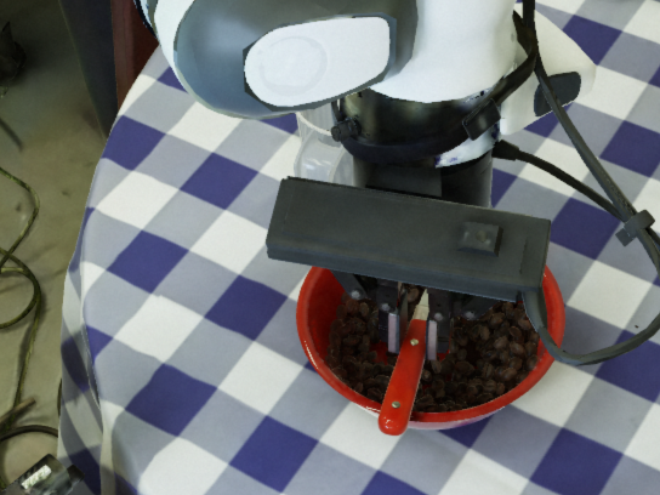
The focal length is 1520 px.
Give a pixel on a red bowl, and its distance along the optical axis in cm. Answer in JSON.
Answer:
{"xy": [309, 301], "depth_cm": 94.4}

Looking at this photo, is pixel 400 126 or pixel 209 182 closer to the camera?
pixel 400 126

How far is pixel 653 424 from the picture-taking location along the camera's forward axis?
0.939 m

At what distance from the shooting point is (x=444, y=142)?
2.428 ft

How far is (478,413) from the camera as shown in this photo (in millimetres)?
882

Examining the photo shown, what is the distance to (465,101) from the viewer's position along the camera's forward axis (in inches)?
28.78

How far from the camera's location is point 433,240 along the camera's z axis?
726mm

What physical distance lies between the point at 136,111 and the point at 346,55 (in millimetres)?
493

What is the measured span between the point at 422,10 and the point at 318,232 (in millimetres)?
120

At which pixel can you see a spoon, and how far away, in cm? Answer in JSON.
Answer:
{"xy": [393, 422], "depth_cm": 86.2}

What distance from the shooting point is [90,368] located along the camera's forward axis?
1.087 metres

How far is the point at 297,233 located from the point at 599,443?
294mm

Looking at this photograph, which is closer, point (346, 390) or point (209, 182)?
point (346, 390)

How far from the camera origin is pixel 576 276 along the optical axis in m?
1.018

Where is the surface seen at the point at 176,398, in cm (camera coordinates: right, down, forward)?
(-9.8, 9.6, 96.4)

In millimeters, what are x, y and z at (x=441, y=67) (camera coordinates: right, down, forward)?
(52, -84, 716)

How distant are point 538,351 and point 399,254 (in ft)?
0.800

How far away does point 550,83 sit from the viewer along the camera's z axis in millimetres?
758
